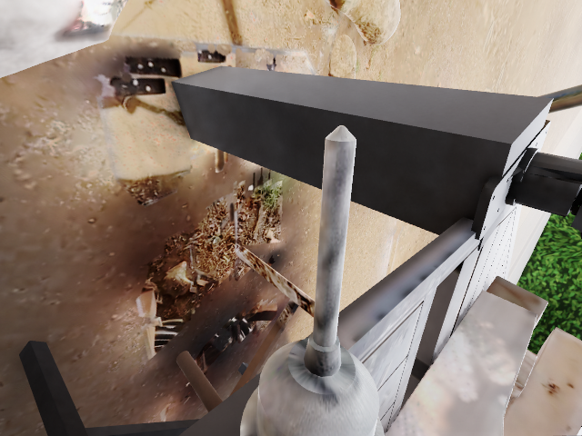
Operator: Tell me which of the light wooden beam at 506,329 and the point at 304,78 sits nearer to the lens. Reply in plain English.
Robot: Comparing how far the light wooden beam at 506,329 and the point at 304,78 are from the camera, the nearer is the light wooden beam at 506,329.
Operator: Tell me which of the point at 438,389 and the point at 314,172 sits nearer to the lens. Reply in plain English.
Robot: Comparing how far the point at 438,389 and the point at 314,172 are from the camera, the nearer is the point at 438,389.
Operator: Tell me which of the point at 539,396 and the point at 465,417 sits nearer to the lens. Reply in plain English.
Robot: Comparing how far the point at 539,396 and the point at 465,417 are from the camera, the nearer is the point at 465,417.
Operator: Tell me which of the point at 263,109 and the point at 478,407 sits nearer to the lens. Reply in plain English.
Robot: Comparing how far the point at 263,109 and the point at 478,407 are from the camera, the nearer is the point at 478,407.
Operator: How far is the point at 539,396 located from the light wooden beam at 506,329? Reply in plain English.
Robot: The distance of the point at 539,396 from the light wooden beam at 506,329 is about 19.5 cm.
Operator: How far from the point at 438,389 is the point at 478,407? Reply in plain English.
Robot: In the real scene, the point at 478,407 and the point at 438,389 are separated by 4.3 cm, point to point.
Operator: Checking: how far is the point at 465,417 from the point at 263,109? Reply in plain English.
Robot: The point at 465,417 and the point at 263,109 are 51.2 cm apart.
